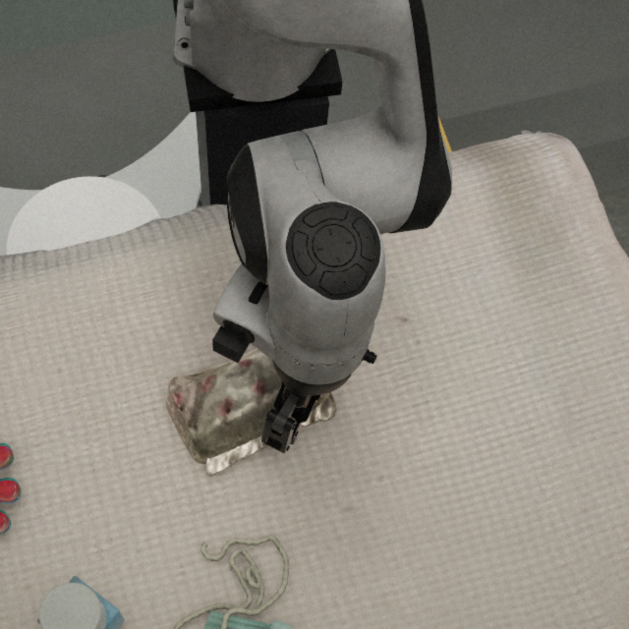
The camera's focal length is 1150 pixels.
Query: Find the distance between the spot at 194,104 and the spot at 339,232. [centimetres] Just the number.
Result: 49
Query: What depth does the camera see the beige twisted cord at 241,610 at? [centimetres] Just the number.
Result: 104
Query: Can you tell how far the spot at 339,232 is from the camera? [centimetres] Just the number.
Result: 83
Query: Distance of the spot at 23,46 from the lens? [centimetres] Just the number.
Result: 213
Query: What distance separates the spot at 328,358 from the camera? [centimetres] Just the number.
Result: 92
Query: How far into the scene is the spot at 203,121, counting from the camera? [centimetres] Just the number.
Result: 131
